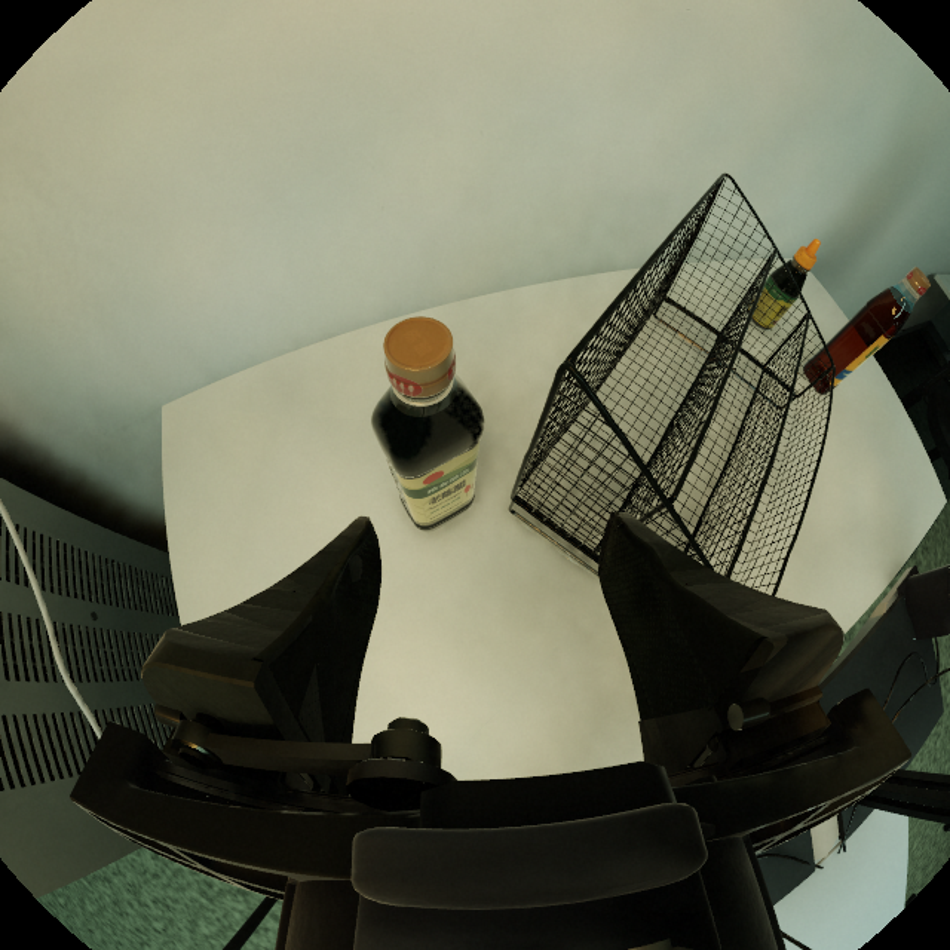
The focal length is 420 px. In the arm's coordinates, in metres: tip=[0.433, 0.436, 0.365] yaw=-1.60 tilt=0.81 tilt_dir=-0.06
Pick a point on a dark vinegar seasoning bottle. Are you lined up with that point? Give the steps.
Dark vinegar seasoning bottle: pixel (422, 362)
Going straight down, the gripper lands at: (466, 603)
Offset right in the picture ≈ -0.025 m
Offset up in the picture ≈ 0.085 m
Picture right, in the arm's axes = (cos(yaw), sin(yaw)) = (cos(-1.60), sin(-1.60)) = (-0.029, -1.000)
Picture up, in the arm's axes = (-sin(yaw), cos(yaw)) = (1.000, -0.029)
Move = offset right × picture right + offset up × picture up = -0.025 × (-0.029, -1.000) + 0.085 × (1.000, -0.029) = (0.086, 0.023) m
Goal = tip + move = (0.433, 0.436) + (0.086, 0.023) = (0.519, 0.459) m
Length of the move = √(0.086² + 0.023²) = 0.089 m
Lined up (within 0.02 m)? 0.089 ≥ 0.02, so no
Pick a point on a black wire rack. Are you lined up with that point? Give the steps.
Black wire rack: pixel (615, 308)
Going straight down, the gripper lands at: (466, 603)
Offset right in the picture ≈ 0.073 m
Offset up in the picture ≈ 0.128 m
Picture right, in the arm's axes = (cos(yaw), sin(yaw)) = (cos(-1.60), sin(-1.60)) = (-0.029, -1.000)
Picture up, in the arm's axes = (-sin(yaw), cos(yaw)) = (1.000, -0.029)
Move = offset right × picture right + offset up × picture up = 0.073 × (-0.029, -1.000) + 0.128 × (1.000, -0.029) = (0.126, -0.077) m
Goal = tip + move = (0.433, 0.436) + (0.126, -0.077) = (0.559, 0.359) m
Length of the move = √(0.126² + (-0.077)²) = 0.148 m
Lined up (within 0.02 m)? 0.148 ≥ 0.02, so no
